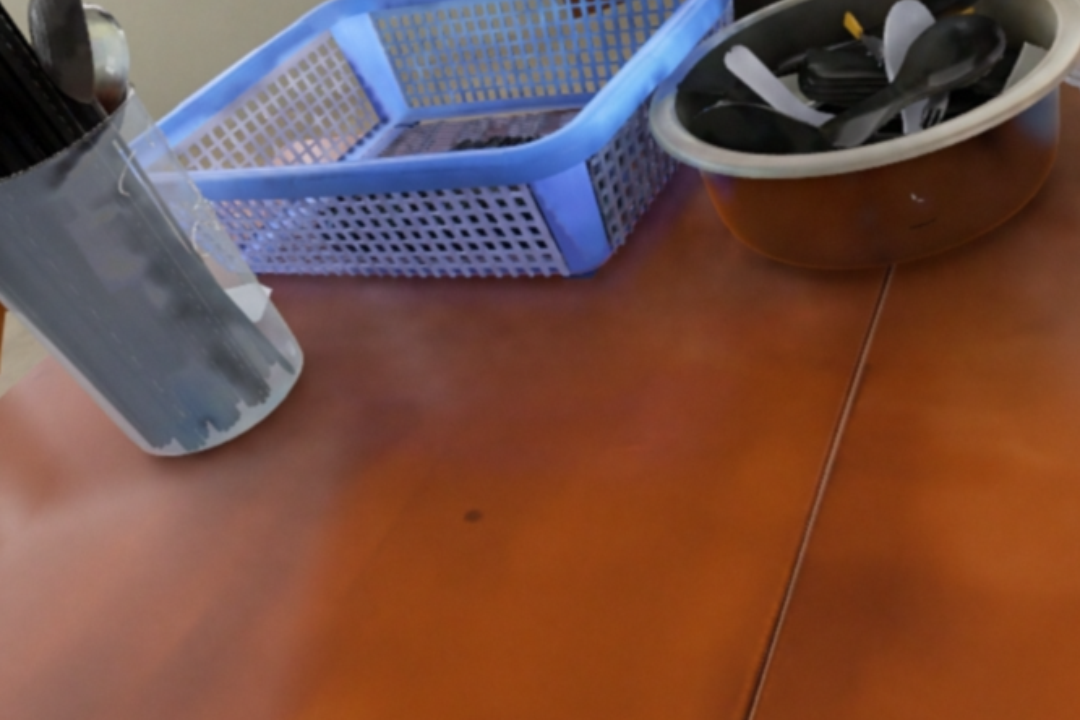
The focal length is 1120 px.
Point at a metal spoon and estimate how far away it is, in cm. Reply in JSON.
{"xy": [55, 28], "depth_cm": 56.7}
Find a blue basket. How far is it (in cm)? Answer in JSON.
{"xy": [707, 7], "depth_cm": 76.3}
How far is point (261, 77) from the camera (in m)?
0.998
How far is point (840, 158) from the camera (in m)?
0.592
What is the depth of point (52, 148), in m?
0.632
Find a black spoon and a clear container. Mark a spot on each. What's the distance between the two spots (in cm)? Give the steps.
Black spoon: at (947, 49), depth ≈ 68.9 cm
Clear container: at (151, 344), depth ≈ 67.5 cm
Offset across the image ≈ 51.4 cm
Depth offset = 68.9 − 67.5 = 1.4 cm
Total distance = √(offset across the image² + depth offset²) = √(51.4² + 1.4²) = 51.4 cm
